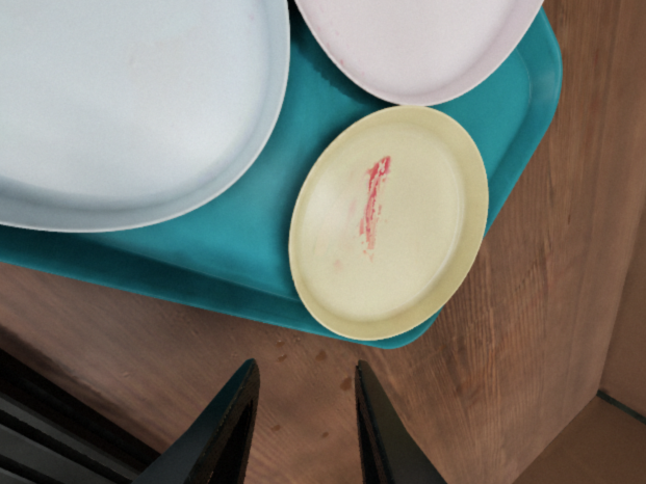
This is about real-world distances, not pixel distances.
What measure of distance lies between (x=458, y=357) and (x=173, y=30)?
413 mm

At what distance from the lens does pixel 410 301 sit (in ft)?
0.757

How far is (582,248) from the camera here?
353 mm

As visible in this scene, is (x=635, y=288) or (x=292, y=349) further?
(x=635, y=288)

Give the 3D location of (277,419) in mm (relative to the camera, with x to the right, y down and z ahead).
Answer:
(-43, 170, 224)

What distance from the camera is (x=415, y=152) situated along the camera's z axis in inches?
7.28

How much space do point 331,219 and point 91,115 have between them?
0.453 feet

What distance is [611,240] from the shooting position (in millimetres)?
383

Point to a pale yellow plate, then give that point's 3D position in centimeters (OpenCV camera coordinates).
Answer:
[408, 250], at (7.8, 0.8, 21.1)

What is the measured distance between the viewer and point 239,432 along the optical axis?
85mm

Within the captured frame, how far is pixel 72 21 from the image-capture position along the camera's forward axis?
0.102 m

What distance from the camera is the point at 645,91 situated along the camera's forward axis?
0.968 feet

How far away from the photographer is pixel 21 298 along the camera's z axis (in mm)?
130

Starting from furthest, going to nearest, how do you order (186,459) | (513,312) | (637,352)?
(637,352)
(513,312)
(186,459)

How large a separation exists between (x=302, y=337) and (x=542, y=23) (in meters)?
0.322

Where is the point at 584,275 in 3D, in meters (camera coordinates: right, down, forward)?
(0.438, 0.057, 0.383)

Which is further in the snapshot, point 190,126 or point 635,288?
point 635,288

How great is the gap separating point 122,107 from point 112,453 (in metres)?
0.214
